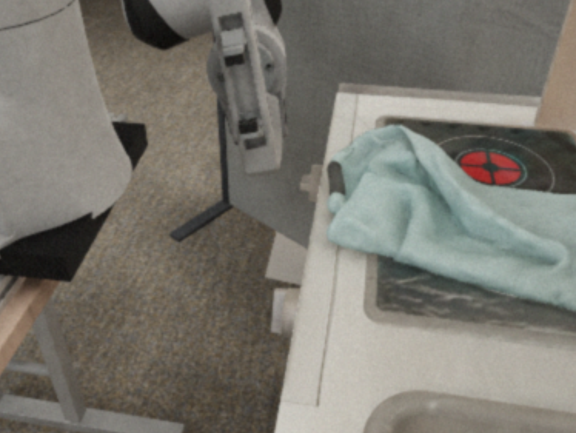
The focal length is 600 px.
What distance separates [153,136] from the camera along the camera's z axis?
1542 mm

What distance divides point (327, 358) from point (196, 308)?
0.746m

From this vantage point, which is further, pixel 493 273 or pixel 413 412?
pixel 493 273

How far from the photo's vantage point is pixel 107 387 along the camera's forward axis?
37.49 inches

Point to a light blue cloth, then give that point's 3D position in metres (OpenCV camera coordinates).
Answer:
[411,196], at (0.092, -0.015, 0.448)

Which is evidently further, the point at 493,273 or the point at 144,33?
the point at 144,33

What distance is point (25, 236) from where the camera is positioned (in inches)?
15.42

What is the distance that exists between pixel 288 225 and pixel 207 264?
0.179m

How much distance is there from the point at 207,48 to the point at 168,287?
1.111m

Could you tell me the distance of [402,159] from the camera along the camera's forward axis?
1.599 feet

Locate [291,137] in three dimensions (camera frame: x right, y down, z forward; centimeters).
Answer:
(0.7, -14.1, 106.6)

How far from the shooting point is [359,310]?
0.398 meters

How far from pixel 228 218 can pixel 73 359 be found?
1.452 feet

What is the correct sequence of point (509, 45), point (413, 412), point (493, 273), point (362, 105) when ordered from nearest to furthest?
point (413, 412) < point (493, 273) < point (362, 105) < point (509, 45)

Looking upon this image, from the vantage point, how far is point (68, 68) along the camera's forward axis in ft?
1.208

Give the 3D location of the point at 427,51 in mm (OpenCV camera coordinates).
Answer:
(188, -223, 804)

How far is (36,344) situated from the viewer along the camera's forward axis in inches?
39.90

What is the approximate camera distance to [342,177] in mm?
485
